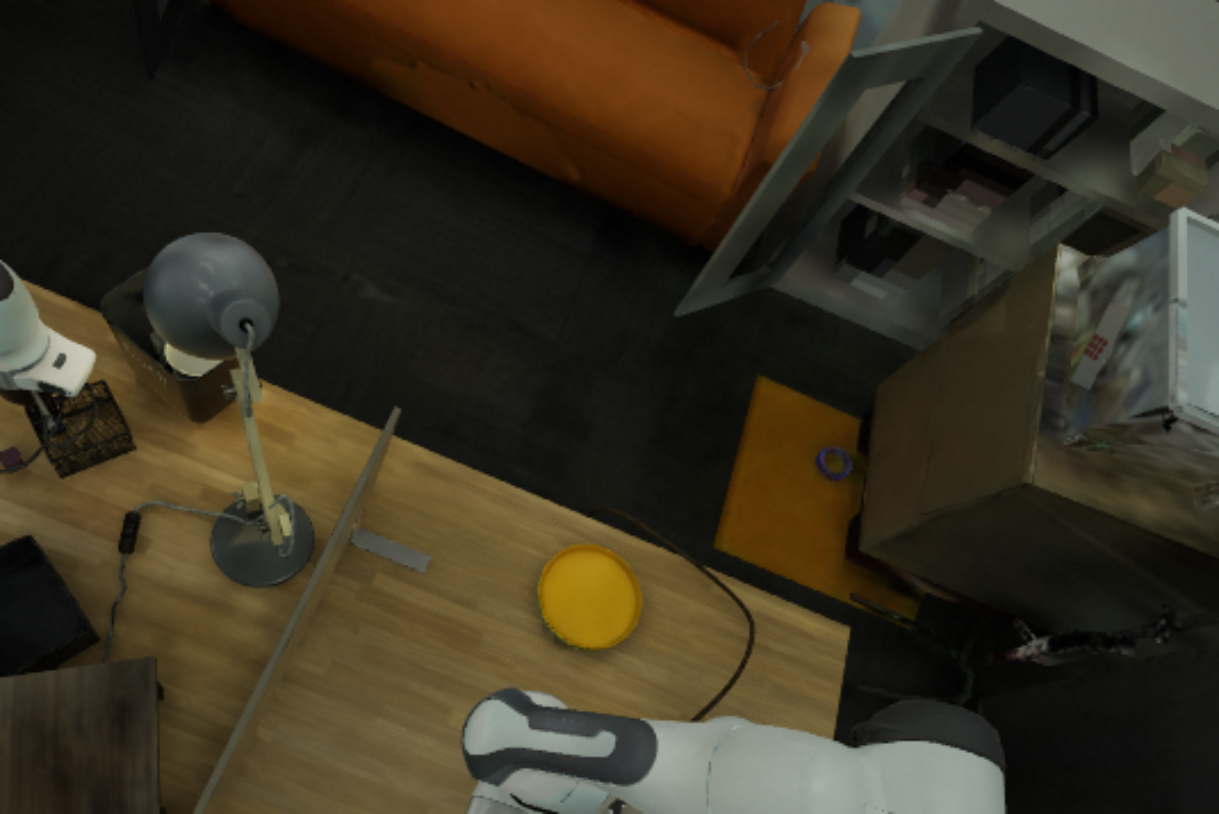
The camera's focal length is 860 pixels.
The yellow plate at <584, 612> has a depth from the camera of 55.0 inches.
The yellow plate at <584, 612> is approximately 7.0 inches in width.
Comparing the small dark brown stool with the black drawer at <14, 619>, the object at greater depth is the black drawer.
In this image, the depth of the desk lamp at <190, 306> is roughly 37.8 inches.
